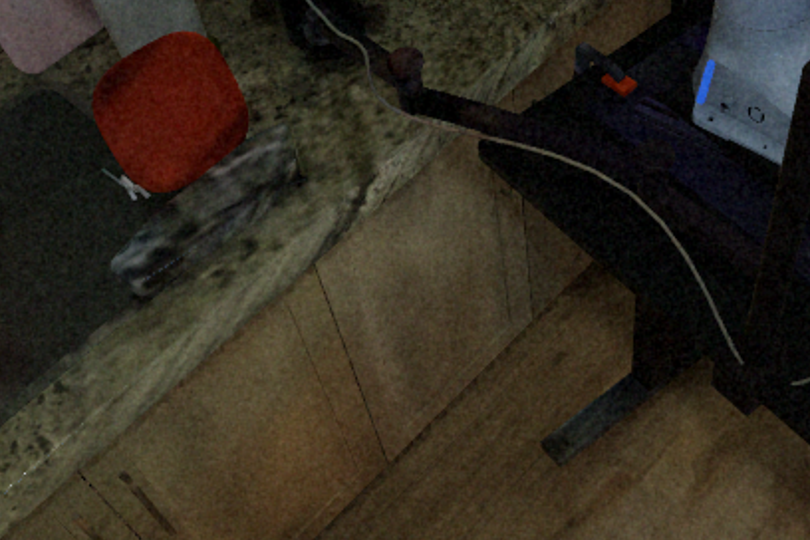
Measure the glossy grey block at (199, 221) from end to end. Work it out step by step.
Real size ≈ 28.5 cm
Edge pixels: (122, 283), (295, 145)
Size in the image = √((295 − 122)² + (283 − 145)²) = 221 px
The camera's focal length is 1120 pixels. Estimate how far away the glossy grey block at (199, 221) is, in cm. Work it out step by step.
Distance from the camera = focal length × real size ÷ size in the image = 1120 × 28.5 ÷ 221 = 144.4 cm
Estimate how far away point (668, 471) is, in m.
2.145
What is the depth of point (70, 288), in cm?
163.4
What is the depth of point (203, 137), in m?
1.480
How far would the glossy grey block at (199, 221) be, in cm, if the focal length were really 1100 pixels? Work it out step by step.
Distance from the camera = focal length × real size ÷ size in the image = 1100 × 28.5 ÷ 221 = 141.9 cm
